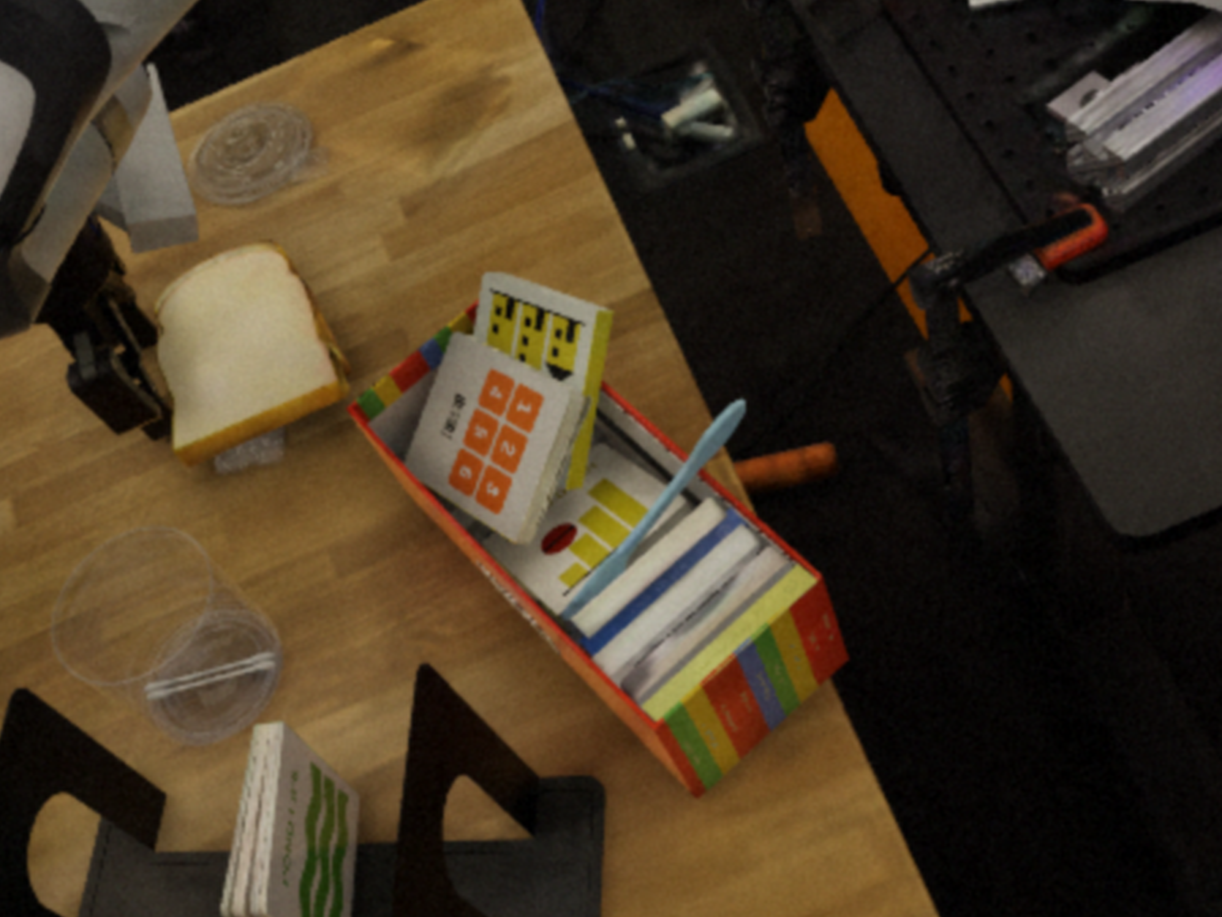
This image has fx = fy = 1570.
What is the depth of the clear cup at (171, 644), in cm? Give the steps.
True size: about 12.6 cm
Edges: (84, 558), (250, 723)
Size in the image = sqrt((250 - 84)^2 + (723 - 558)^2) = 234 px
Distance = focal length * true size / size in the image = 1570 * 12.6 / 234 = 84.5 cm
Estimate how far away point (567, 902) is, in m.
0.77
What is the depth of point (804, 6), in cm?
100.9
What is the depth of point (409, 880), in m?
0.64
